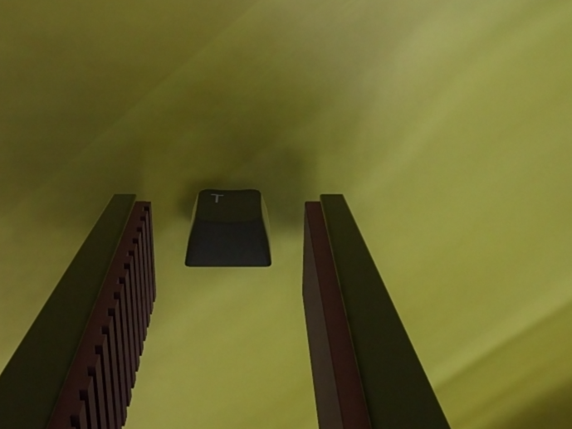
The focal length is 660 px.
What advance is still needed to bring the fingertips level with point x=202, y=239? I need it in centimeters. Answer: 0.6
what's the side-to-side gap from the fingers to point x=200, y=228
I need it in centimeters. Positive means right. Answer: -0.6
What is the distance that the fingertips are from point x=214, y=192? I need it in centimeters. Answer: 2.0
Sideways, where's point x=202, y=239 compared to the fingertips? I need it in centimeters. Count right as positive. Answer: -0.5
